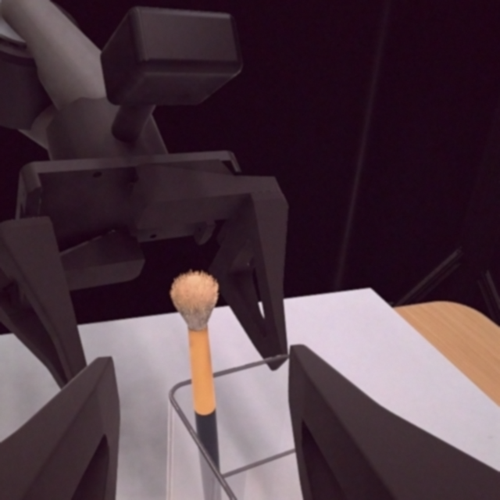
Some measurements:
(1) Could you work out the full three-part move from my fingertips to the point at x=126, y=73, in inches?
Solution: The point at x=126, y=73 is 0.9 in left, 1.3 in up and 4.9 in forward.
(2) How far forward along the gripper's axis does the makeup brush at x=187, y=297 sit relative to the gripper's fingertips, in inches?
Solution: 2.0 in in the pointing direction.
(3) What's the left-right and up-down distance between where the gripper is pointing and the point at x=199, y=404, in inches?
Solution: Shift it 0.1 in left and 2.3 in down.
